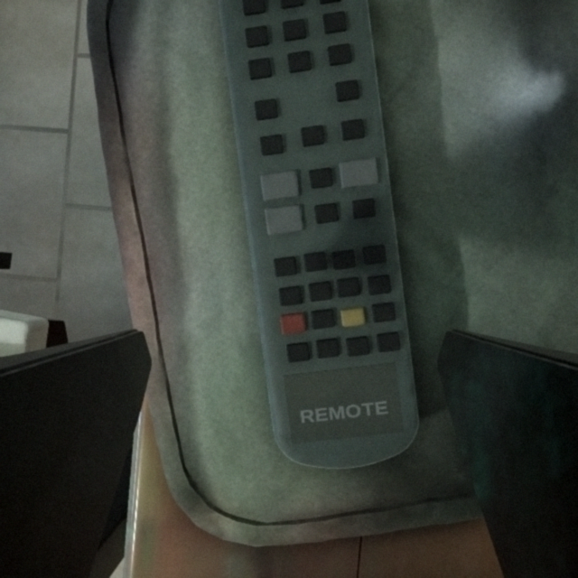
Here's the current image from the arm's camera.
Euclidean distance to the remote control near x=352, y=248 from fingertips (millimetres): 48
the spot at pixel x=264, y=201 L-R distance from jaws (millimetres): left by 9
fingertip-to-spot at pixel x=176, y=110 distance (millimetres): 103
TCP lateral offset to the spot at pixel x=116, y=131 (millimetres): left by 61
